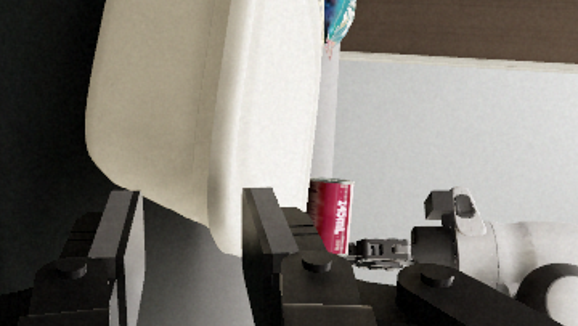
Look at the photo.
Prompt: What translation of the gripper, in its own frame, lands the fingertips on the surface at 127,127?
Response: 1.7 cm to the left, 1.6 cm up, 3.8 cm forward.

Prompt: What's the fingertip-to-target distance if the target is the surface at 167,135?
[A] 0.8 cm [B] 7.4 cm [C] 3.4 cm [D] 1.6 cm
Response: C

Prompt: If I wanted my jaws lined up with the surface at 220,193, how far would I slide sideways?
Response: 0.7 cm to the right.

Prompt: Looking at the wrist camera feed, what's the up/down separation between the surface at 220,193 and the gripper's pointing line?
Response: 0.7 cm up.

